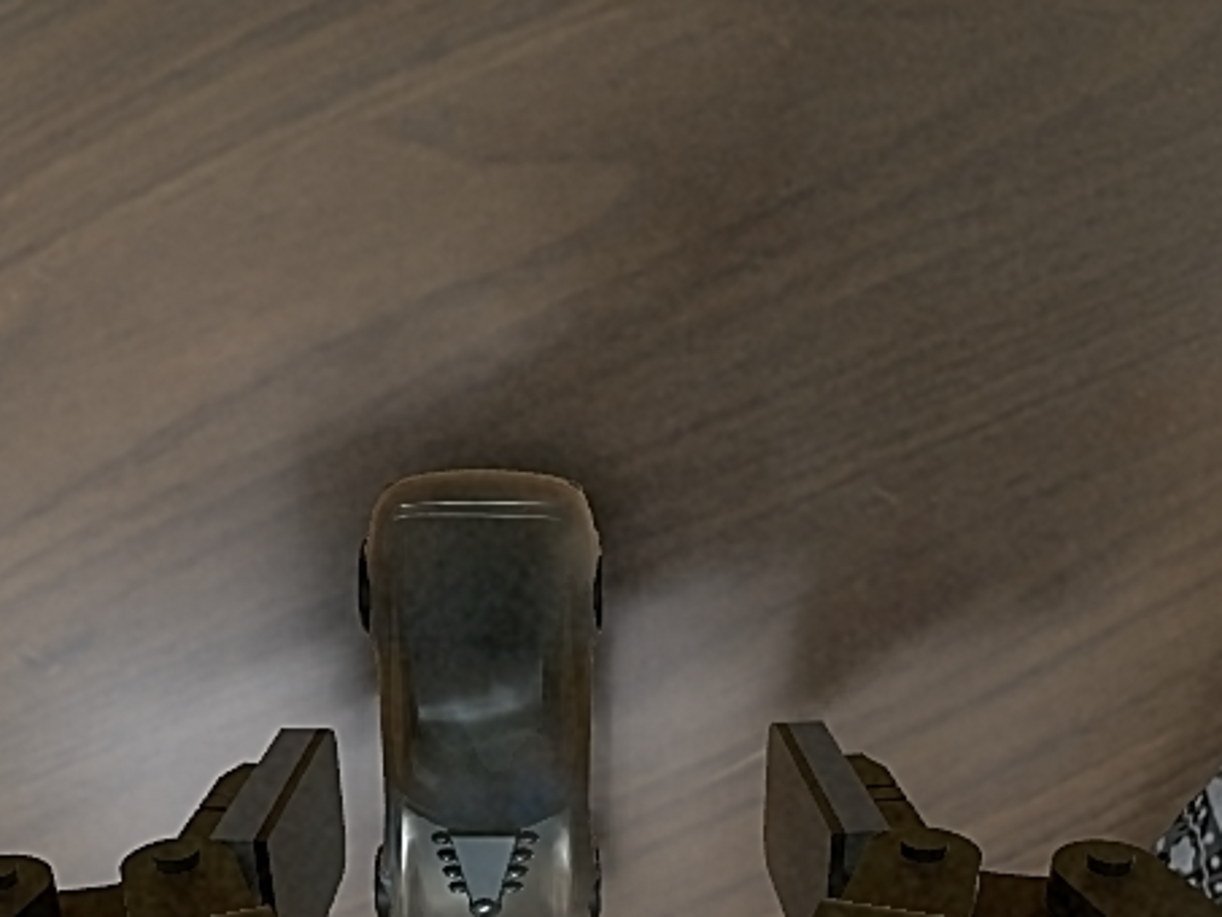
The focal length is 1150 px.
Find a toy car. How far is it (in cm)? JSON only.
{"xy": [484, 632], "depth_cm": 15.6}
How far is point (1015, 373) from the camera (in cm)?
17.5
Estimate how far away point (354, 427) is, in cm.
16.9
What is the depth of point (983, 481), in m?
0.179
